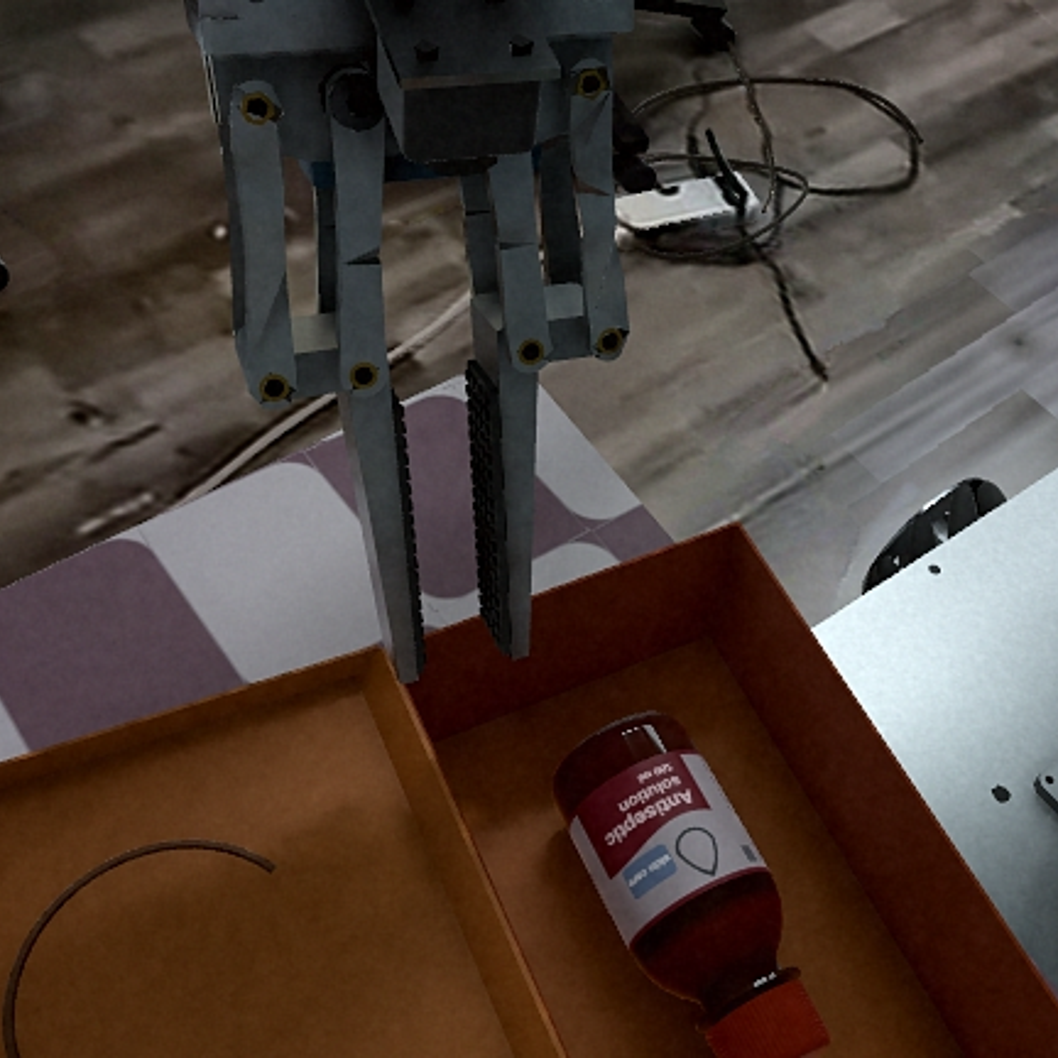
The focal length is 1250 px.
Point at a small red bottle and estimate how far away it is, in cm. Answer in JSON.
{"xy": [677, 821], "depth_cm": 35.1}
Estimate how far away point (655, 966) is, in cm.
34.4
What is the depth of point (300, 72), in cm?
23.2
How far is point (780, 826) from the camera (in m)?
0.405
